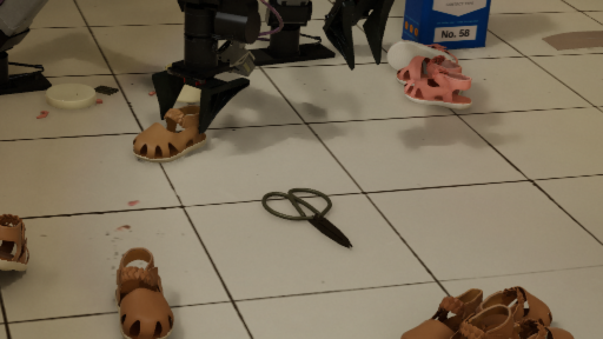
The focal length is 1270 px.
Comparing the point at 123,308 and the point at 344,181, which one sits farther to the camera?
the point at 344,181

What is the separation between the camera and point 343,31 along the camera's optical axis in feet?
6.904

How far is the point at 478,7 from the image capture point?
2777 mm

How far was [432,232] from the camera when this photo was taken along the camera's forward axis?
1.962m

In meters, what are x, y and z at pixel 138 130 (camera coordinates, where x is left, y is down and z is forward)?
(0.289, -0.070, 2.256)

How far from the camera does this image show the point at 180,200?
200.5 cm

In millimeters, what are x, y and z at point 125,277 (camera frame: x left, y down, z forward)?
(226, 139, 1635)

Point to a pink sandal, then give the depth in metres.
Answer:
[457,81], 2.434 metres

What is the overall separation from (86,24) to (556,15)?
3.723 feet

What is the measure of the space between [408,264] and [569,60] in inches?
42.69

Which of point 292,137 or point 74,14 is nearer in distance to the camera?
point 292,137

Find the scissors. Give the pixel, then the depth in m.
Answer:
[342,239], 1.902 m

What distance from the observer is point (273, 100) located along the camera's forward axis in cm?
243.5

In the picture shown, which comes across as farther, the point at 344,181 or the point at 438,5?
the point at 438,5

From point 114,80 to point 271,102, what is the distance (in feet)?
1.031

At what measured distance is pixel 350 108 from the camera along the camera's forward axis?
2.423 metres

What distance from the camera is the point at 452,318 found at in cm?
169.4

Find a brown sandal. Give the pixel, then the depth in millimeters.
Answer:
(158, 150), 2148 millimeters

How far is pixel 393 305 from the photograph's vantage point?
68.81 inches

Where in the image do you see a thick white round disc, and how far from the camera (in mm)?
(85, 95), 2345 mm

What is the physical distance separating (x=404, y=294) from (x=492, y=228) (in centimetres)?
27.5
